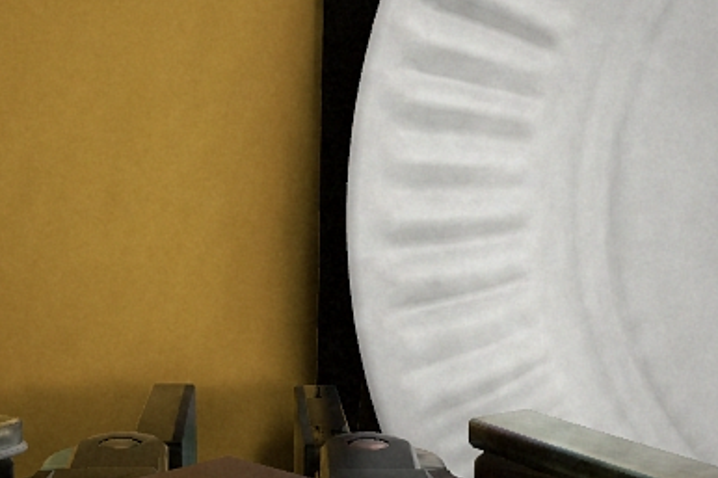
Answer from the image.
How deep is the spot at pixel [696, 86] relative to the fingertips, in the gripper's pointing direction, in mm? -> 8
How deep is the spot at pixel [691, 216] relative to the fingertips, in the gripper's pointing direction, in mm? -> 8
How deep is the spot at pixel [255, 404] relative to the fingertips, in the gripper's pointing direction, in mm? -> 10
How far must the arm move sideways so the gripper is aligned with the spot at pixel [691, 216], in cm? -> right: 7.4
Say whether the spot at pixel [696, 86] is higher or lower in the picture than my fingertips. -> higher
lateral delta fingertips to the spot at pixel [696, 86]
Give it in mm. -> right: 75
